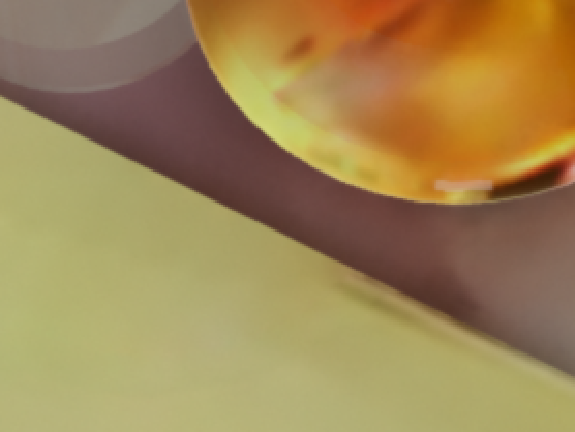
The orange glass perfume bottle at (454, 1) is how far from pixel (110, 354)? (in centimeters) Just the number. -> 8.3
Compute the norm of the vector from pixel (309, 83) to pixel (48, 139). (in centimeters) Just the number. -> 6.6
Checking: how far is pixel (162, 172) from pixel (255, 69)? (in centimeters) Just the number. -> 5.4
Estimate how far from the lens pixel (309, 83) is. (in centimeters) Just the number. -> 55.4
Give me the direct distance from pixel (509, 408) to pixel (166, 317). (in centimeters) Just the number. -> 5.3
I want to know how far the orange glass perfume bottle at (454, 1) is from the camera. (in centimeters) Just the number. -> 54.5
